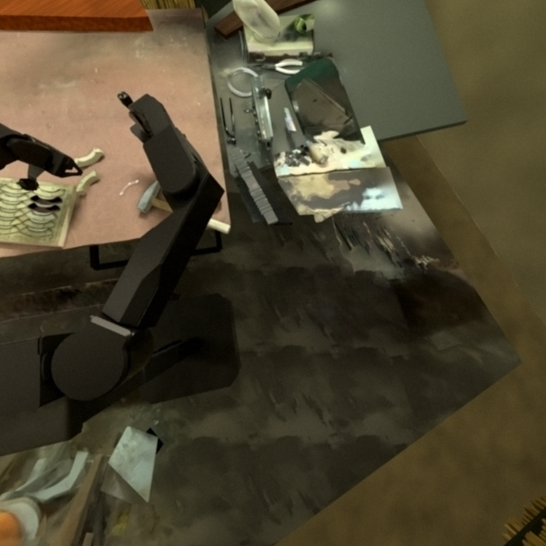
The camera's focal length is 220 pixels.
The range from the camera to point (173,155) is 0.422 metres.
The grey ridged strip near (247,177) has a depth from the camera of 0.739 metres.
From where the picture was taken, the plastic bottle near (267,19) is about 0.791 metres away.
